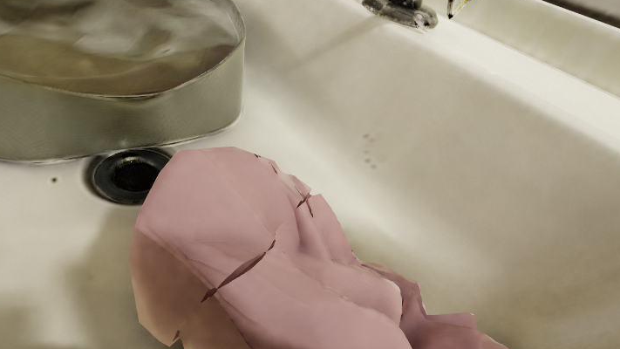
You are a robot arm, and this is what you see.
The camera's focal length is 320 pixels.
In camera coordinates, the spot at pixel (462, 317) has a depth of 13.1 centimeters.
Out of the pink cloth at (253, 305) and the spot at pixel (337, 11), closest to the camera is the pink cloth at (253, 305).
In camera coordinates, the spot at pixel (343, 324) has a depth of 8.6 centimeters.
